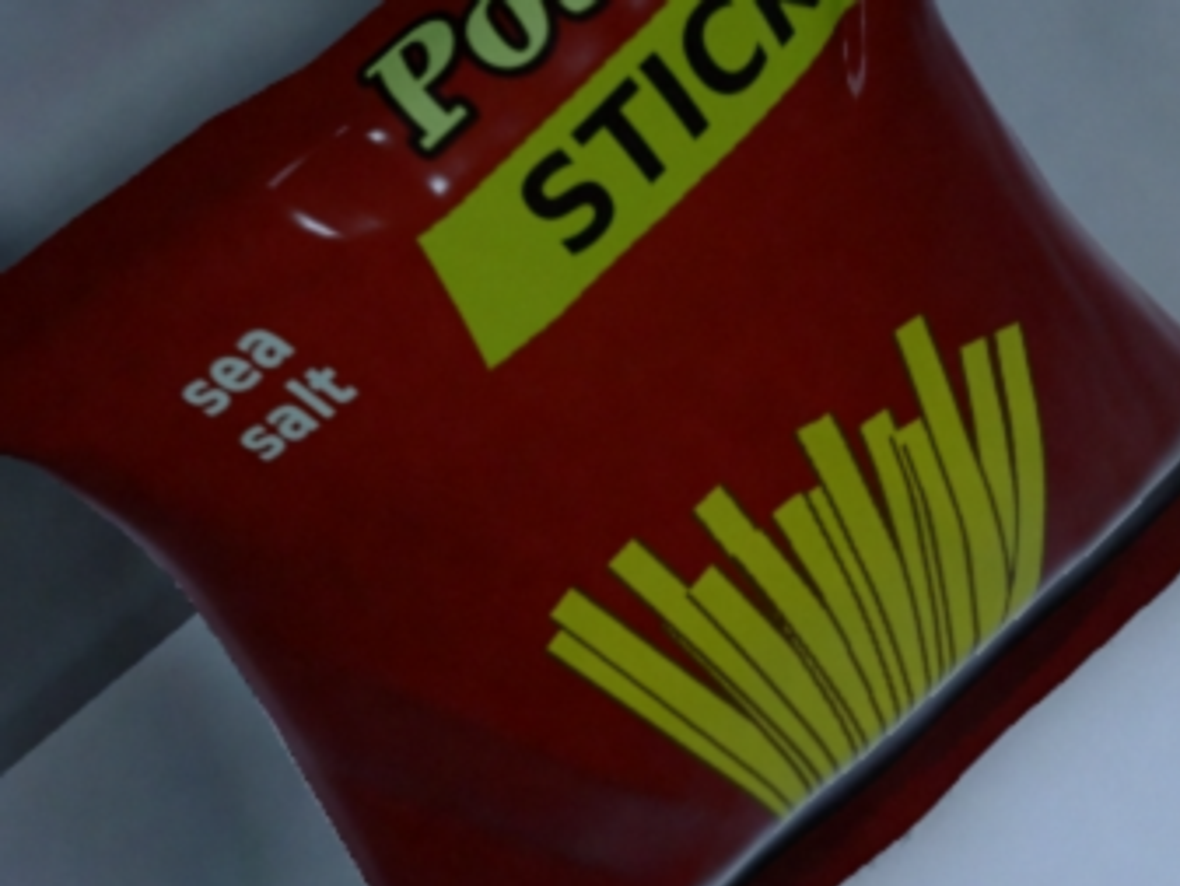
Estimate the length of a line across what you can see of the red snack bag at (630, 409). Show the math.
Real size ≈ 11.4 cm
Opposite edges: (269, 717), (994, 100)
Size in pixels = √((994 − 269)² + (717 − 100)²) = 952 px
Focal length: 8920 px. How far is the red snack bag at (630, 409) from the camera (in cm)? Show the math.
Depth = focal length × real size / size in pixels = 8920 × 11.4 / 952 = 106.8 cm
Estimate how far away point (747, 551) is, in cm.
105.8
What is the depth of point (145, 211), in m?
1.022
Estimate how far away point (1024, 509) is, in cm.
108.3
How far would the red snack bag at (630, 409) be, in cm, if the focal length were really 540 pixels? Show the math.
Depth = focal length × real size / size in pixels = 540 × 11.4 / 952 = 6.5 cm
